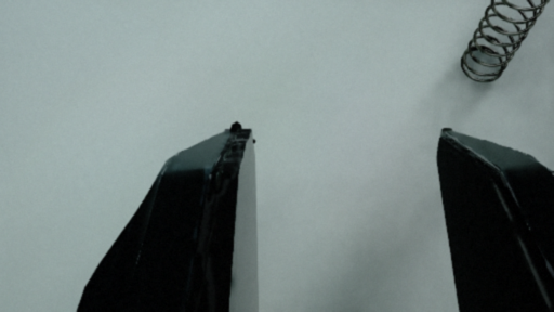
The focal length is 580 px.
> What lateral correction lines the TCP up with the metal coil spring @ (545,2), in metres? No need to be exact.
0.07 metres to the right
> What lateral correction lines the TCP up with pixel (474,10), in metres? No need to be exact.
0.06 metres to the right
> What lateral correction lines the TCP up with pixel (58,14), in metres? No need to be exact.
0.10 metres to the left
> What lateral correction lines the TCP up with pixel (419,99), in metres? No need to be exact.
0.04 metres to the right
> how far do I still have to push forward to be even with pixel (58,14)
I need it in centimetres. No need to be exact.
13 centimetres
